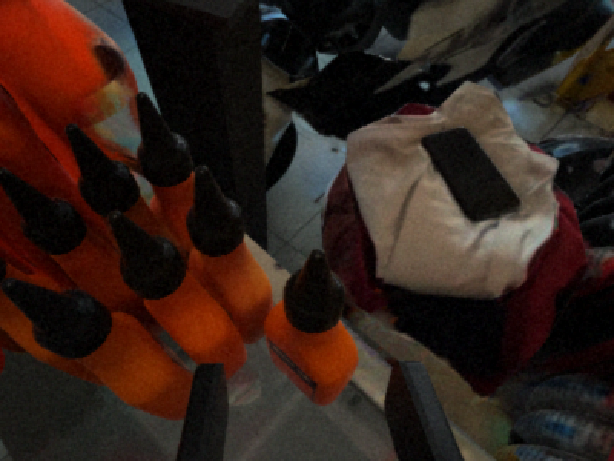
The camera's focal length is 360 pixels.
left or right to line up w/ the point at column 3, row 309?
left
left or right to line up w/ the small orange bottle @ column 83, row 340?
left
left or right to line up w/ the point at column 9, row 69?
left
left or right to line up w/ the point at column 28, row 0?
left
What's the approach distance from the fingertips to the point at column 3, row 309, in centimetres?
6.0 cm
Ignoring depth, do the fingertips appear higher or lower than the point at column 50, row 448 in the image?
higher
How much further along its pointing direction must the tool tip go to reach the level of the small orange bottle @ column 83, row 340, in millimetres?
30 mm
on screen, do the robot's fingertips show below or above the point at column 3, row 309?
below
